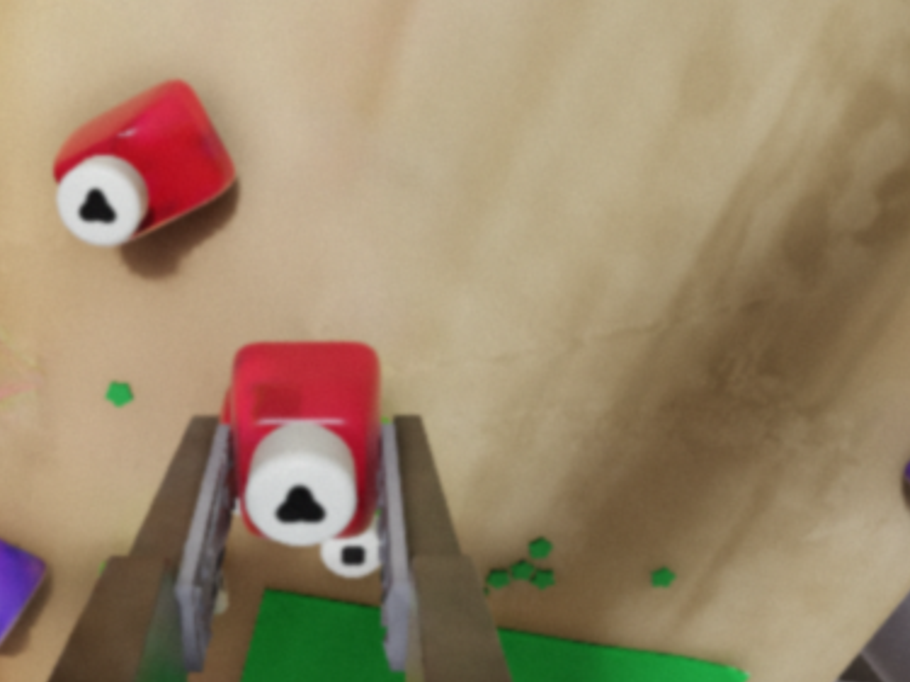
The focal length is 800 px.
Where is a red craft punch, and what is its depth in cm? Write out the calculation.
Location: (302, 435)
Edge pixels: (233, 442), (378, 442)
Size in the image = 378 - 233 = 145 px
Physical size: about 2.2 cm
Depth = focal length * physical size / size in the image = 800 * 2.2 / 145 = 12.1 cm
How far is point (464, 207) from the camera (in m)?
0.181
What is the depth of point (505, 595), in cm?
24.0
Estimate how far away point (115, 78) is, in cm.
16.7
